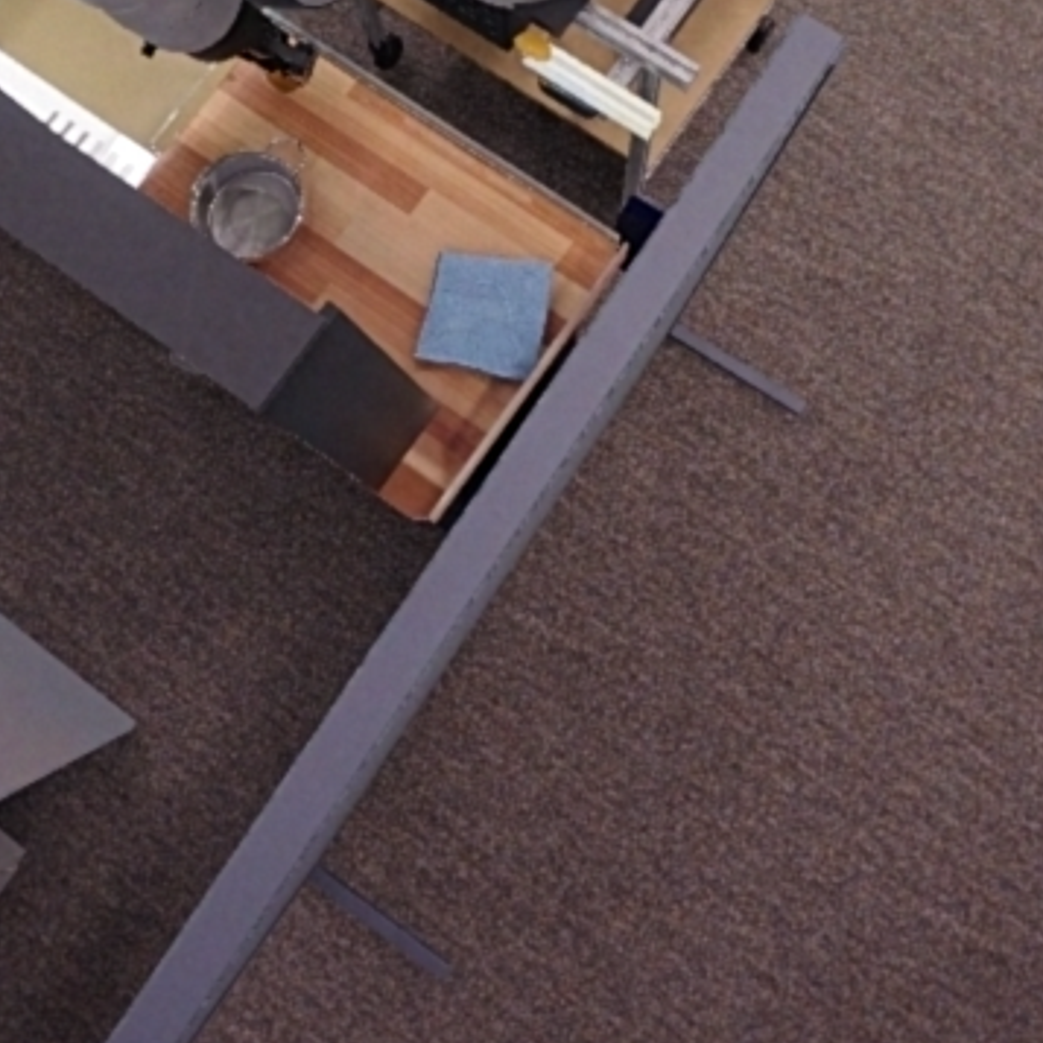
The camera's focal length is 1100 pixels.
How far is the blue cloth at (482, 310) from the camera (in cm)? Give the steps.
Real size ≈ 10.0 cm
Edge pixels: (429, 298), (544, 324)
Size in the image = √((544 − 429)² + (324 − 298)²) = 118 px
Distance = focal length × real size / size in the image = 1100 × 10.0 / 118 = 93.2 cm
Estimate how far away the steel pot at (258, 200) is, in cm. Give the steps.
Real size ≈ 9.7 cm
Edge pixels: (189, 200), (303, 200)
Size in the image = 303 − 189 = 114 px
Distance = focal length × real size / size in the image = 1100 × 9.7 / 114 = 93.6 cm
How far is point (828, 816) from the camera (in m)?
1.339
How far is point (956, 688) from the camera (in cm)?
136.1
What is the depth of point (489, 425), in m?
0.920
